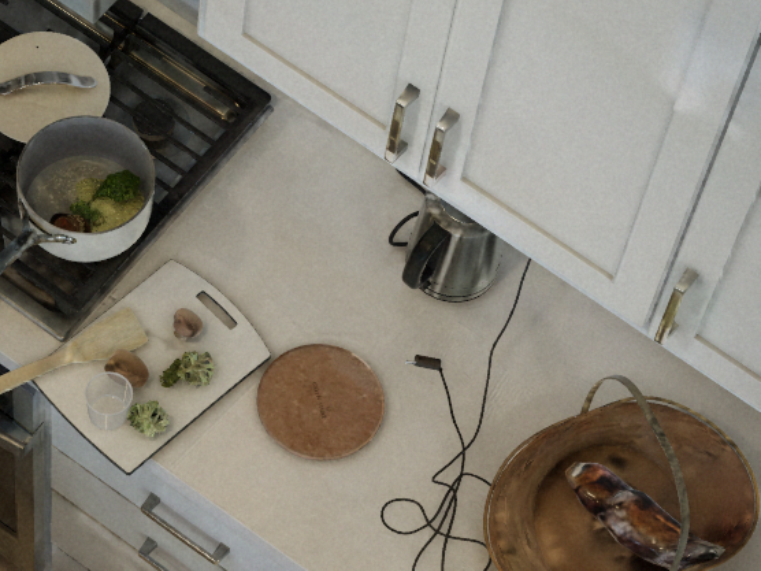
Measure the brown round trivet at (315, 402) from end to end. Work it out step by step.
Physical size ≈ 18.7 cm
Endpoints: (256, 402), (384, 402)
Apparent size = 384 - 256 = 128 px
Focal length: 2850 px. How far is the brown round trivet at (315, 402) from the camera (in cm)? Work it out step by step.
Depth = focal length × physical size / apparent size = 2850 × 18.7 / 128 = 416.4 cm
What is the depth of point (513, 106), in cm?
347.9
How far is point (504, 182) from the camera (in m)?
3.625
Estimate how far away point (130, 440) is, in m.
4.093
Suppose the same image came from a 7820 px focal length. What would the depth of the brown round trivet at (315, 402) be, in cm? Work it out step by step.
Depth = focal length × physical size / apparent size = 7820 × 18.7 / 128 = 1142.5 cm
